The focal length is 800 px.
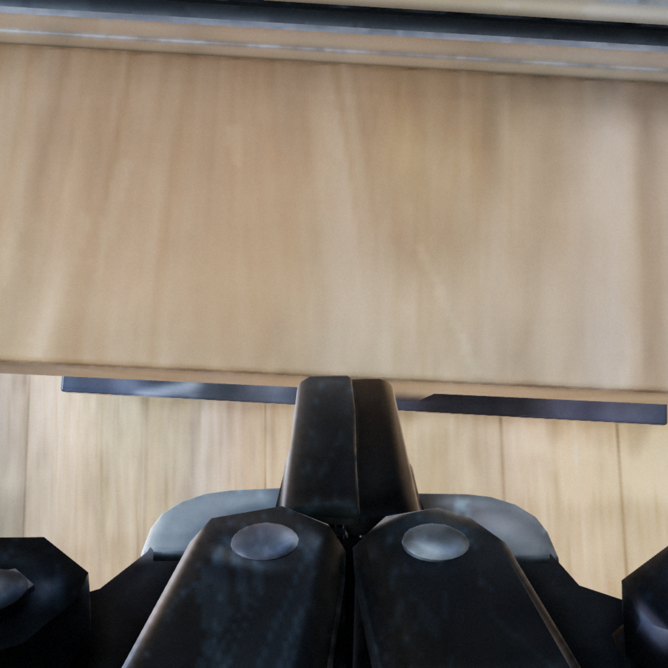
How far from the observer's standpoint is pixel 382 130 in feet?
0.561

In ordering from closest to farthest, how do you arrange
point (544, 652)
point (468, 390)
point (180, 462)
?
point (544, 652) < point (468, 390) < point (180, 462)

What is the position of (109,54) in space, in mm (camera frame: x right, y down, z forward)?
(-48, -60, 171)

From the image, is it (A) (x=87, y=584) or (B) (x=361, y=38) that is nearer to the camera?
(A) (x=87, y=584)

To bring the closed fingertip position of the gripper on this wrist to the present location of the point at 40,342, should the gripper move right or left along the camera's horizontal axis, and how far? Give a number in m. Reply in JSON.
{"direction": "left", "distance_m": 0.061}

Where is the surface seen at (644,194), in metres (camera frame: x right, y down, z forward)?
(0.067, -0.030, 0.171)

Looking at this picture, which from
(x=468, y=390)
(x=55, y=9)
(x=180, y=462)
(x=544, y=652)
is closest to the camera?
(x=544, y=652)

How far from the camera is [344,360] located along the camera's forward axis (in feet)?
0.536

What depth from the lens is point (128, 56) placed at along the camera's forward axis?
0.562ft

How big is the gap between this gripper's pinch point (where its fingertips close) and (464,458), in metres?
0.838

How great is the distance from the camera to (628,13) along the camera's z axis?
148mm

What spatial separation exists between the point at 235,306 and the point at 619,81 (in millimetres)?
97

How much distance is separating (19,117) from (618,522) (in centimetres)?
88.2

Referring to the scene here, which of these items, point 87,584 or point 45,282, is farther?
point 45,282

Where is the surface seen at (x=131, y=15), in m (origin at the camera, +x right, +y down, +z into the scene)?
(-0.040, -0.063, 0.157)

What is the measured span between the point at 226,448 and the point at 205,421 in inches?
1.59

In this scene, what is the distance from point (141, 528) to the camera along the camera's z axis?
902 millimetres

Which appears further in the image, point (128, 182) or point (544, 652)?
point (128, 182)

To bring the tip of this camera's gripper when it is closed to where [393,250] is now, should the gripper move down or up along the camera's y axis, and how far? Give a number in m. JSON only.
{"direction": "up", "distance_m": 0.033}

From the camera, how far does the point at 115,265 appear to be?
0.165 m

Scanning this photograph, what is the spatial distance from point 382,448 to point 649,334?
107mm

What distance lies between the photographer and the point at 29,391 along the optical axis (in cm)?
92.2

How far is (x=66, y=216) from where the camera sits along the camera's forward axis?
0.166 m

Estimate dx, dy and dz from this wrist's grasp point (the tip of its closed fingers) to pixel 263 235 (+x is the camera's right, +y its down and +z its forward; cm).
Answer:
(-1.6, -3.6, 6.1)

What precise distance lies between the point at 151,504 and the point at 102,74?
792mm

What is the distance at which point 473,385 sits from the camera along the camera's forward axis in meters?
0.169
